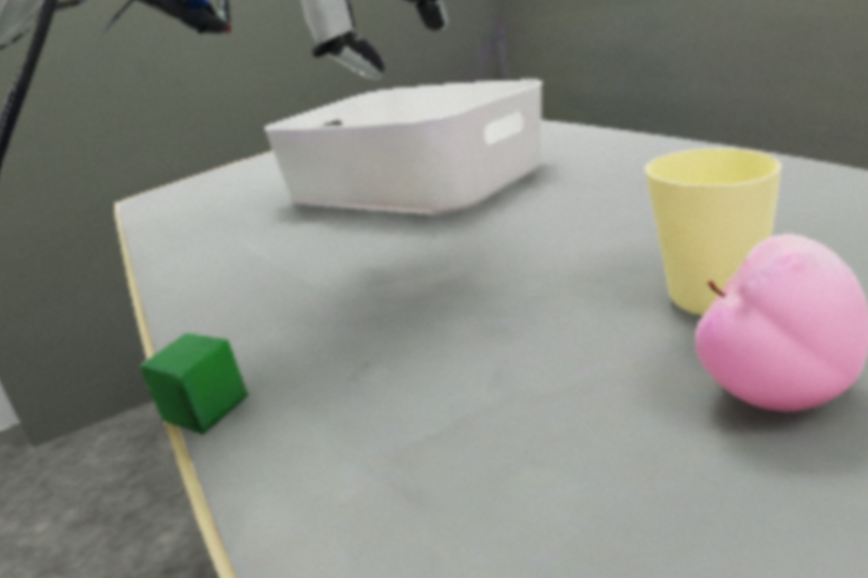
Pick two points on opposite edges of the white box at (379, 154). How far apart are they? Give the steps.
Physical size ≈ 28.7 cm
Edge pixels: (278, 162), (540, 142)
Size in the image = √((540 - 278)² + (162 - 142)²) = 263 px
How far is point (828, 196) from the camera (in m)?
0.523
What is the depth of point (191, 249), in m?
0.625
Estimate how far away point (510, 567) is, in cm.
21.9
